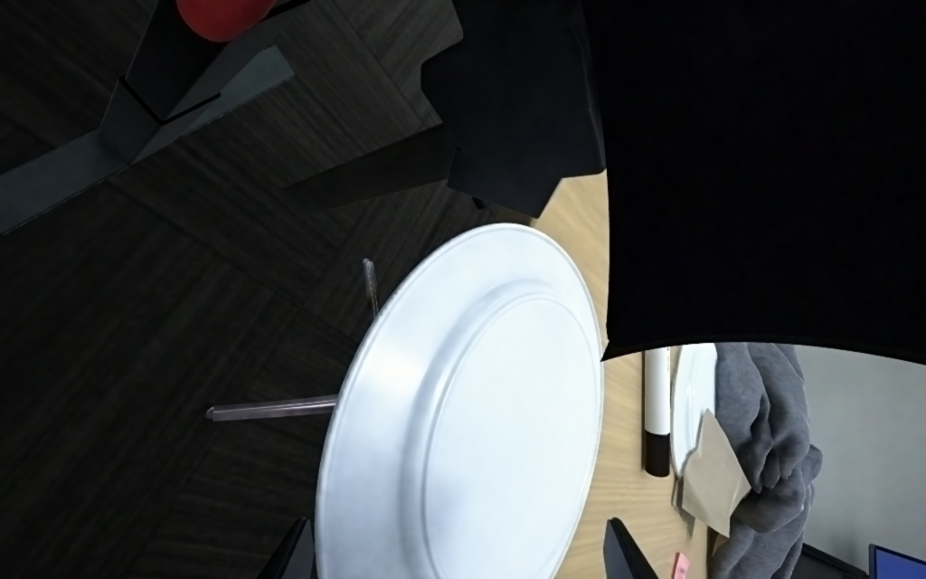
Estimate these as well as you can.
[request] For alignment with the white black marker near column 657, row 417, is a rightward move of the end effector required? Write 1 for yes and 0 for no.
[reply] 1
[request] For alignment with the white plate near column 424, row 419, is a rightward move of the end effector required? Write 1 for yes and 0 for no.
[reply] 0
[request] For alignment with the surface at column 407, row 441, is a rightward move of the end effector required? Write 1 for yes and 0 for no.
[reply] 0
[request] For alignment with the surface at column 647, row 406, is a rightward move of the end effector required? Write 1 for yes and 0 for no.
[reply] 1
[request] What forward advance puts the fingertips level with the white black marker near column 657, row 417? Measure in inches.
[reply] About 7.2 inches.
[request] The surface at column 468, row 549 is the target. How far do I shift sideways and vertically to align? Measure in inches.
[reply] 0.1 inches to the right, 1.7 inches down.
[request] Looking at this wrist-camera photo, should the end effector go up or down to be pointed right at the white plate near column 424, row 419?
[reply] Up.
[request] In the eye-in-hand camera, how far vertically is the surface at column 407, row 441 from the gripper's approach line? Measure in inches.
[reply] 0.2 inches up.
